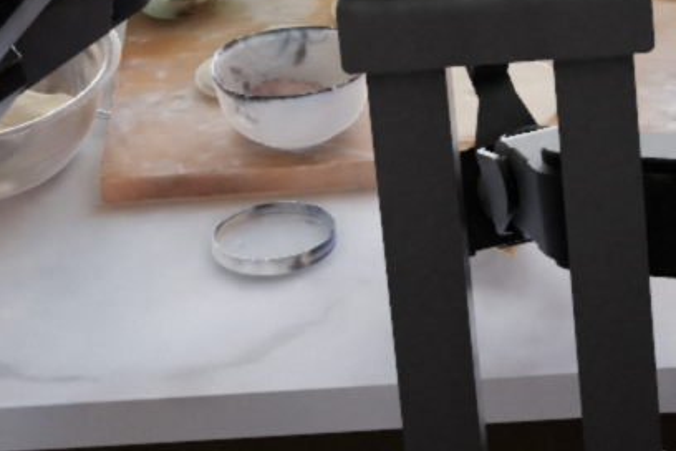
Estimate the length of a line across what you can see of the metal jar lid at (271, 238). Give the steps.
True size ≈ 8.8 cm
Edges: (212, 245), (336, 231)
Apparent size = √((336 − 212)² + (245 − 231)²) = 125 px
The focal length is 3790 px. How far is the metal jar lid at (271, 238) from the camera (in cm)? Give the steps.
Distance = focal length × true size / apparent size = 3790 × 8.8 / 125 = 266.8 cm
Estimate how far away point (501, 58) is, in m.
1.887
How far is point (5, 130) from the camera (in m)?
2.623
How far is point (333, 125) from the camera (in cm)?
264.5
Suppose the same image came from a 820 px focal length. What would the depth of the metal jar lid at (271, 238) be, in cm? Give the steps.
Distance = focal length × true size / apparent size = 820 × 8.8 / 125 = 57.7 cm
